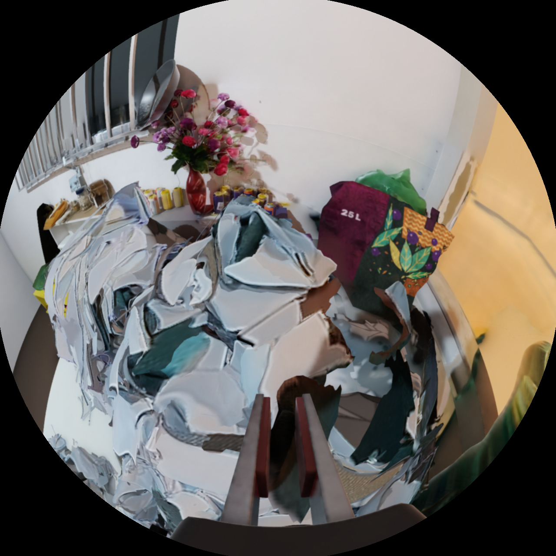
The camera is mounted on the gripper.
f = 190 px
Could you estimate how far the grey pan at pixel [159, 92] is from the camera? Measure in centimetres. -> 32.7 cm
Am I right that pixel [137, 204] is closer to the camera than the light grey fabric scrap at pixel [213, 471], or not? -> No
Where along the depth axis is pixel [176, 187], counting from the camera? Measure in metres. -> 0.573 m
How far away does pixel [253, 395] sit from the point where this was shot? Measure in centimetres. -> 17.0 cm
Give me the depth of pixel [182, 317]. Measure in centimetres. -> 21.2 cm
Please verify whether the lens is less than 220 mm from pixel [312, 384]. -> Yes
